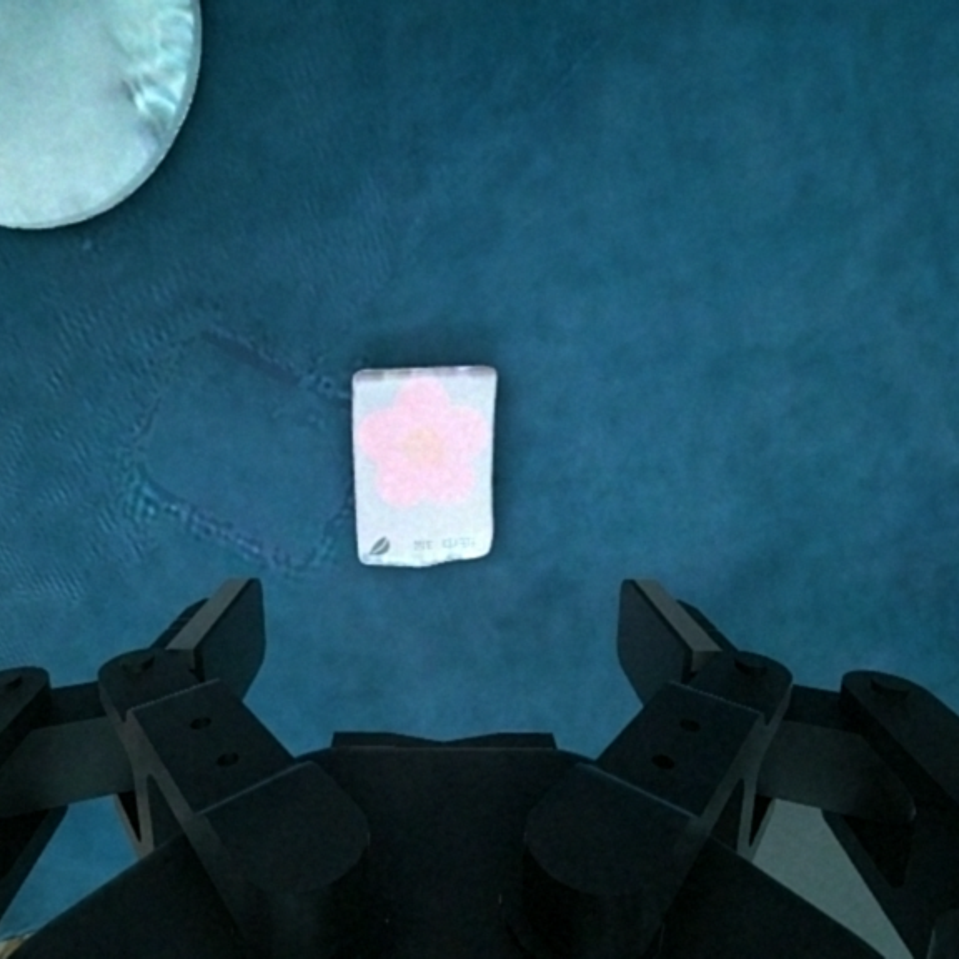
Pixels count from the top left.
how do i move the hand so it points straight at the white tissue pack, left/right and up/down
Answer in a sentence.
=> You'd go 9 millimeters to the left and 8 millimeters up.
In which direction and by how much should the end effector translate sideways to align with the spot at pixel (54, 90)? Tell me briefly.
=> Maybe 132 millimeters to the left.
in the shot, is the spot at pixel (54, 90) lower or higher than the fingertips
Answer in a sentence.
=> The spot at pixel (54, 90) is higher in the shot.
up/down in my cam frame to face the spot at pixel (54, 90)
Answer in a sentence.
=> That's a move up.
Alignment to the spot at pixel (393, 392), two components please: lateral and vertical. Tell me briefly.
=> 18 millimeters to the left and 46 millimeters up, roughly.
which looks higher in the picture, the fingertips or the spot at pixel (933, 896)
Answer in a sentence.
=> In the picture, the fingertips appear higher than the spot at pixel (933, 896).
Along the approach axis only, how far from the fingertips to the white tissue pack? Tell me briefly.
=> Approximately 94 millimeters.
